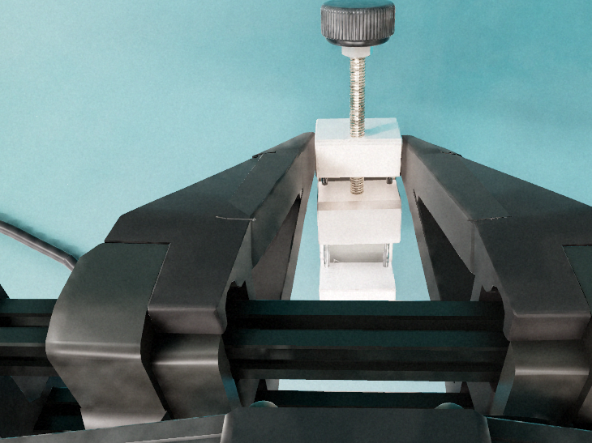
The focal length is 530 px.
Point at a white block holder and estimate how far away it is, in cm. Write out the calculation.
Location: (361, 180)
Endpoints: (314, 148), (402, 148)
Span in the image = 402 − 314 = 88 px
Actual span ≈ 2.5 cm
Distance = focal length × actual span / span in the image = 530 × 2.5 / 88 = 15.1 cm
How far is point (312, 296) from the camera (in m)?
0.225
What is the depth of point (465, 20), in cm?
20.2
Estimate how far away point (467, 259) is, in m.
0.098
